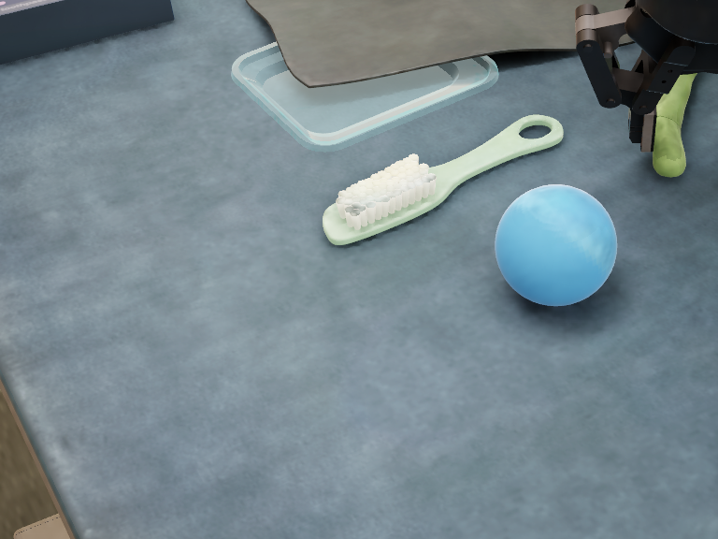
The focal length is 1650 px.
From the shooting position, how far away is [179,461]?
0.794 m

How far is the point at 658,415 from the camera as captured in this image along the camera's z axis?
800 millimetres

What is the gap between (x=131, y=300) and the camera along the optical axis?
0.880 meters

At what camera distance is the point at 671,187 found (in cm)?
92.5

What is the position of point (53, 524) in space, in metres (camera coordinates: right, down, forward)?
(-0.314, 0.262, 1.695)

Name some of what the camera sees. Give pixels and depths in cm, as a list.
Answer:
- blue ball [569,240]: 81.7 cm
- light green brush [401,197]: 90.8 cm

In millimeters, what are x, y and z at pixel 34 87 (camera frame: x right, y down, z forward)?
(-203, -113, 1028)

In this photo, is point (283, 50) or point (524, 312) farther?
point (283, 50)

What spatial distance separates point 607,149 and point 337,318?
0.204 metres

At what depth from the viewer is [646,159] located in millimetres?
945

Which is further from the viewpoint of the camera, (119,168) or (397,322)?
(119,168)

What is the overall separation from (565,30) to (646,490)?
0.371 meters

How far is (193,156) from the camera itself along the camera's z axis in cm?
96.9

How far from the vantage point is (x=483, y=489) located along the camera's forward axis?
30.38 inches

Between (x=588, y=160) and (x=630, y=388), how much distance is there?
180 mm

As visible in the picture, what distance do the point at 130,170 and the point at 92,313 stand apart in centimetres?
11.9

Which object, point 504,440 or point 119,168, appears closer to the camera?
point 504,440

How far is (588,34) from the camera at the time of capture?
33.25 inches
